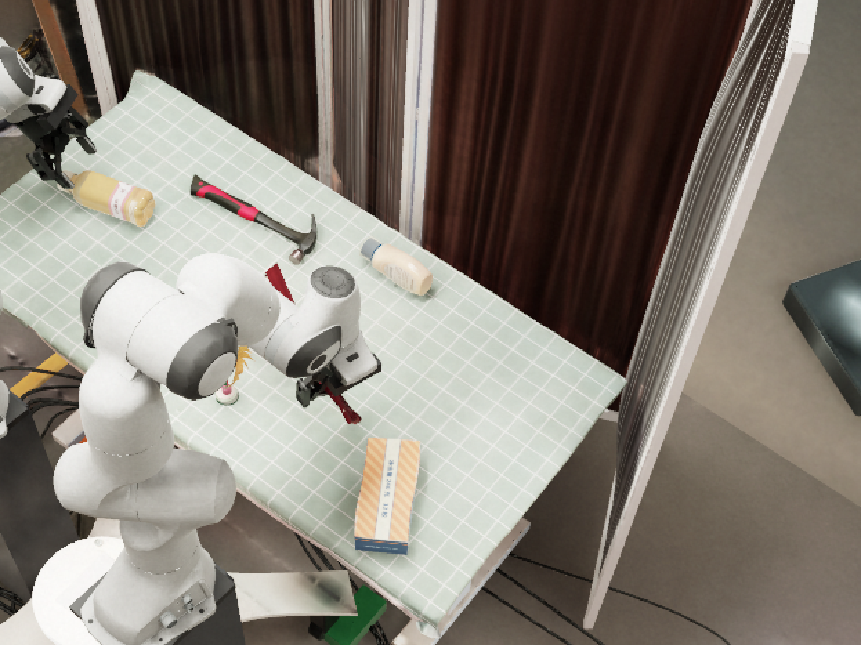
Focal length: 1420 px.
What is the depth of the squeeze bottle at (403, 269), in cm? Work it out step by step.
Real size ~ 12.7 cm
Edge pixels: (374, 250), (430, 287)
Size in pixels = sqrt((430 - 374)**2 + (287 - 250)**2) = 67 px
Distance = focal length * real size / size in pixels = 1420 * 12.7 / 67 = 269.2 cm
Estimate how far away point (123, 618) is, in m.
2.217
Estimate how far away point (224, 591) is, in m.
2.324
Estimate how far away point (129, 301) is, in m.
1.771
